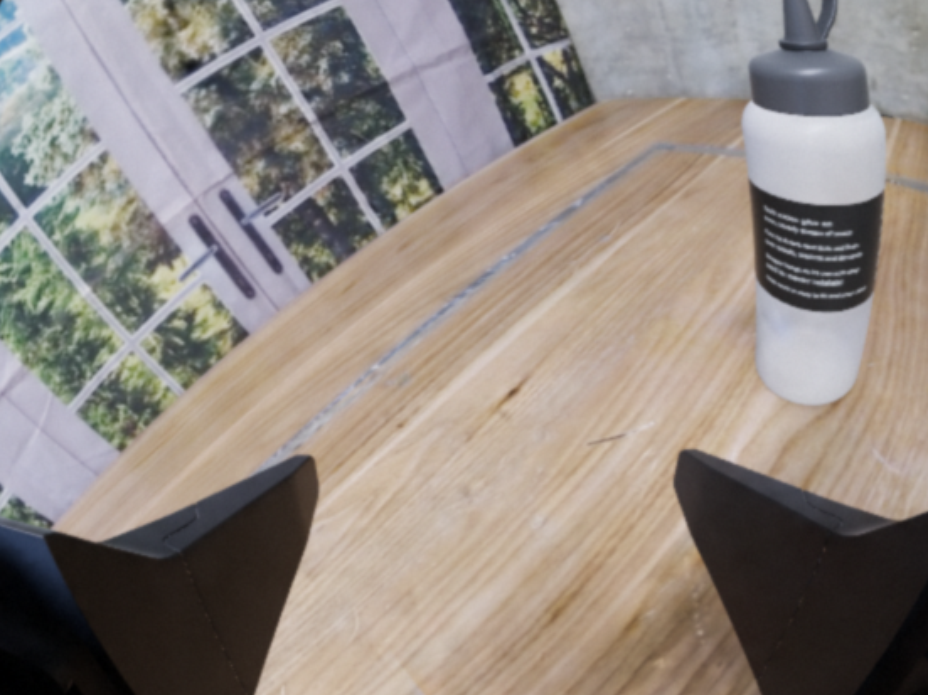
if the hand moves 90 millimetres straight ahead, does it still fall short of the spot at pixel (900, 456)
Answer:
No.
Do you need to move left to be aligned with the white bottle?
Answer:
No.
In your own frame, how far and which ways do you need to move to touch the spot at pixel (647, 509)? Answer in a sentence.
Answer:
To land the fingertips on the spot at pixel (647, 509), translate the gripper 75 millimetres right, 65 millimetres down and 78 millimetres forward.
